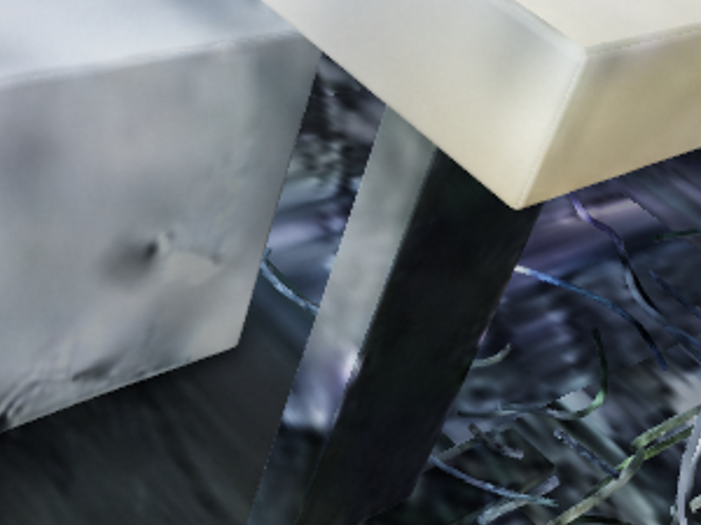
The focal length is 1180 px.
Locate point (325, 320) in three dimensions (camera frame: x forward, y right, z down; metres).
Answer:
(0.865, -0.018, 0.043)

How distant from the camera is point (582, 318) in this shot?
57.31 inches

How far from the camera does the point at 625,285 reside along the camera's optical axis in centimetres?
154.0

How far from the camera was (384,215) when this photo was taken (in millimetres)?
795

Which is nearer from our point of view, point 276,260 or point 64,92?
point 64,92

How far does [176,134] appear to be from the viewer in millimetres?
966

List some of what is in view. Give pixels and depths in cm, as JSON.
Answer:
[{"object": "light wood desk", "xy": [512, 29], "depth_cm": 18.9}, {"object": "light gray box", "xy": [24, 180], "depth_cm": 88.2}]

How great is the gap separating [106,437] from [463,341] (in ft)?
1.18

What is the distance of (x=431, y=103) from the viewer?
20.6 cm

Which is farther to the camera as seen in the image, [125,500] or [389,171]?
[125,500]

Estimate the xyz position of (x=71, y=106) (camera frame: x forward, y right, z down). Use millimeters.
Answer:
(869, -207, -116)

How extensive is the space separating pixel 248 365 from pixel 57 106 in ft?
1.44

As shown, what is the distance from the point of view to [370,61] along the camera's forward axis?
215 mm

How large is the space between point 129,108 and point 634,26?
2.474 feet

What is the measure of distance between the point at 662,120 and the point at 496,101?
37 mm

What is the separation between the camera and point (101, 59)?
871mm

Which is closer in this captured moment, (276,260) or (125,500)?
(125,500)

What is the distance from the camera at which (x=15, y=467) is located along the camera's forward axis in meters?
1.03
